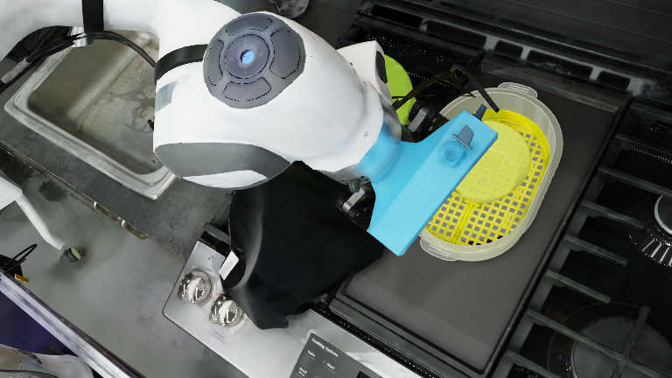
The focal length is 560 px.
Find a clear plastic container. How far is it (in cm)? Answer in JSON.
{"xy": [504, 94], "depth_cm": 79.5}
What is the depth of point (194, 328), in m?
0.88
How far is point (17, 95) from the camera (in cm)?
131.9
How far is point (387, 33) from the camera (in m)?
1.01
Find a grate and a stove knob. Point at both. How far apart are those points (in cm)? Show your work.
Grate: at (515, 344), depth ~ 71.1 cm
Stove knob: at (197, 288), depth ~ 86.9 cm
Difference in the image plane ~ 44.7 cm
Depth difference = 86.9 - 71.1 = 15.8 cm
Total distance = sqrt(difference in the image plane**2 + depth difference**2) = sqrt(44.7**2 + 15.8**2) = 47.4 cm
